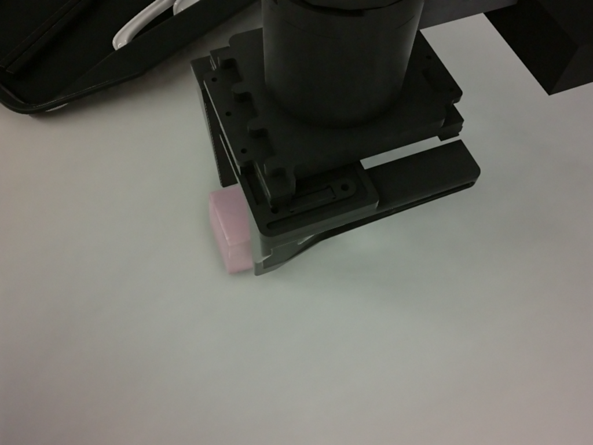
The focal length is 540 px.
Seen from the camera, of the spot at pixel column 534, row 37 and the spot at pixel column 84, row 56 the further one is the spot at pixel column 84, row 56.
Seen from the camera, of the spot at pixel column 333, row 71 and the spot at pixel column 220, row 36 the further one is the spot at pixel column 220, row 36.
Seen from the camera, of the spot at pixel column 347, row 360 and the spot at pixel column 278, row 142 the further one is the spot at pixel column 347, row 360.
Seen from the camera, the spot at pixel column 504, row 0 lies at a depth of 20.9 cm.
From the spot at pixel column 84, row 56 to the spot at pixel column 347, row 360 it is 26.9 cm.
